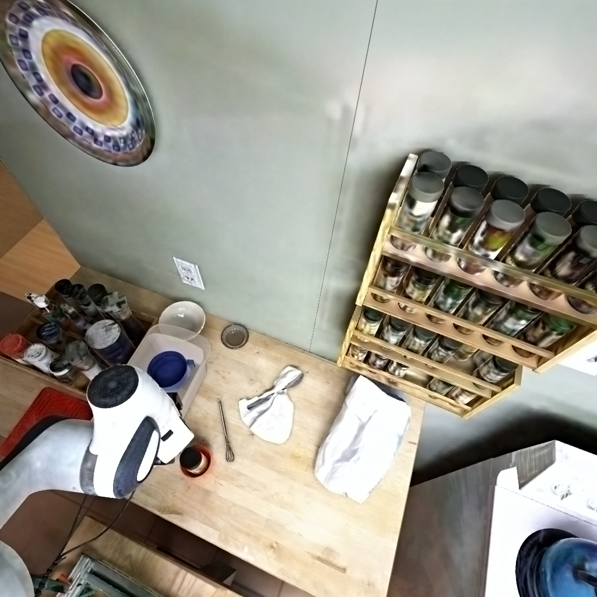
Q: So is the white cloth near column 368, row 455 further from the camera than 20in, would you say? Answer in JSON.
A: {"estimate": true}
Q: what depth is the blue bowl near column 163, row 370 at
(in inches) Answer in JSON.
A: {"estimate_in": 41.4}
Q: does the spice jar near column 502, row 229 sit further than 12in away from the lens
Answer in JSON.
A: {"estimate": true}
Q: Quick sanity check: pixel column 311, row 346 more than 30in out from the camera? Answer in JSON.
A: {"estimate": true}
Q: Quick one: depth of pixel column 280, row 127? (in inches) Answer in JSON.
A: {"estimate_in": 21.3}
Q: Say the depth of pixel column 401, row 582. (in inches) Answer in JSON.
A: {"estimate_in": 53.0}
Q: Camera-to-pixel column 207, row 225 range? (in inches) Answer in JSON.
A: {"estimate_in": 31.6}
